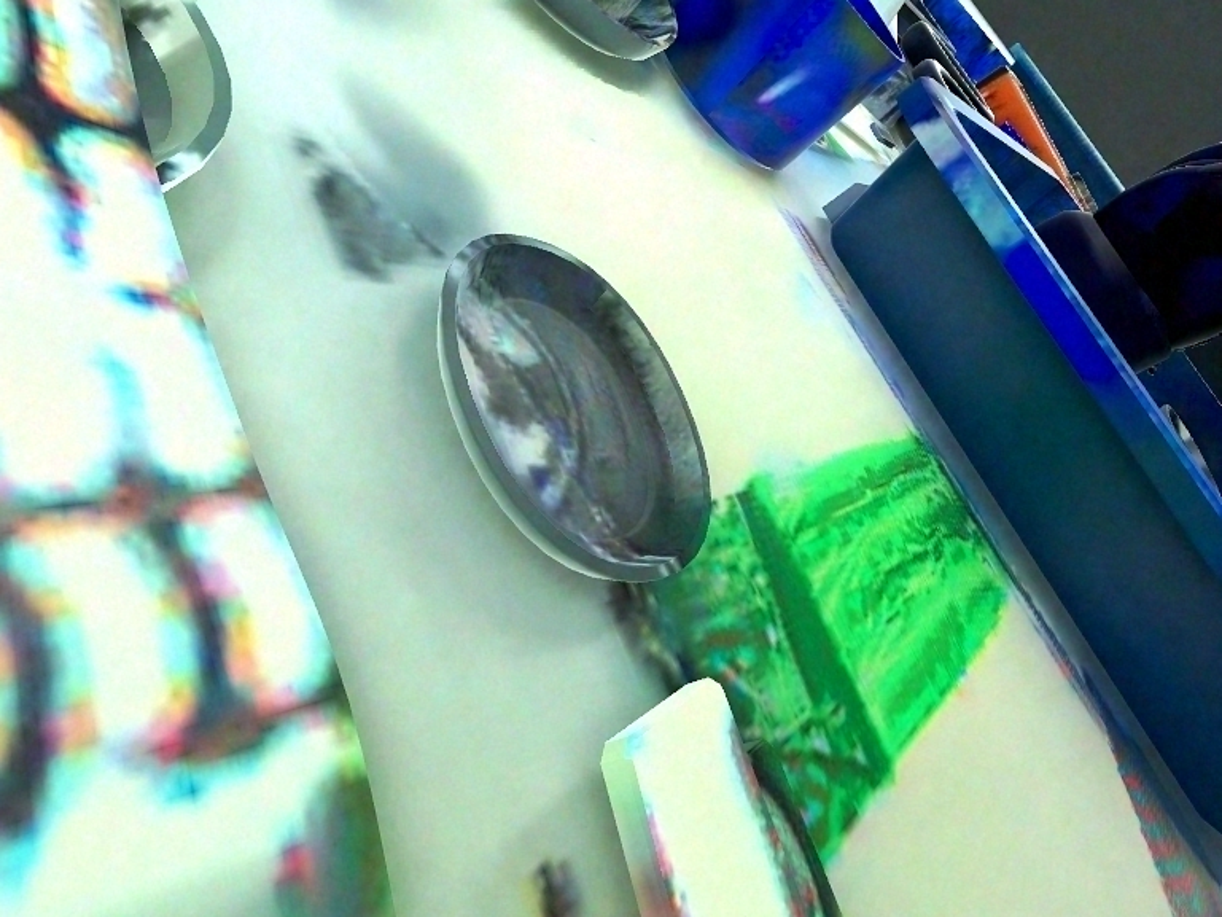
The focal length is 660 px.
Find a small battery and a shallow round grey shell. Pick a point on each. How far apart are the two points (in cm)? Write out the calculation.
Small battery: pixel (727, 865), depth ~ 7.2 cm
Shallow round grey shell: pixel (583, 459), depth ~ 9.9 cm
Difference across the image ~ 4.7 cm
Depth difference = 9.9 - 7.2 = 2.7 cm
Distance = sqrt(difference across the image**2 + depth difference**2) = sqrt(4.7**2 + 2.7**2) = 5.4 cm
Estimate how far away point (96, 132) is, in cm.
6.2
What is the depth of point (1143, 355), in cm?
29.6
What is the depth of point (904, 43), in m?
0.491
